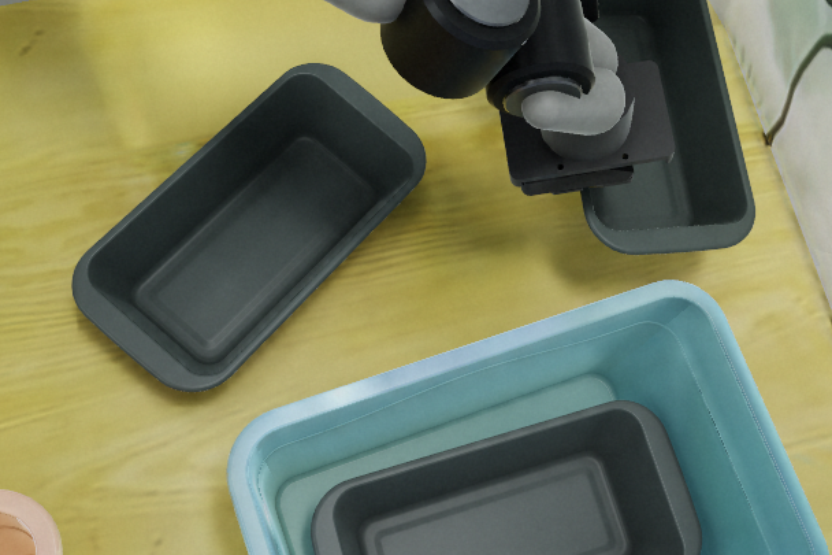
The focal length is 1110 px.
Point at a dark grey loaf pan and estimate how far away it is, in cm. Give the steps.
Pixel: (348, 169)
Opposite edges: (121, 350), (374, 97)
Apparent size = sqrt((374 - 121)^2 + (350 - 97)^2) = 358 px
Physical size ≈ 25.5 cm
Distance from the camera = focal length * physical size / apparent size = 1110 * 25.5 / 358 = 79.1 cm
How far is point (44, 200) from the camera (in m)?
0.808
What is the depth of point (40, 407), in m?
0.760
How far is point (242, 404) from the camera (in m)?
0.788
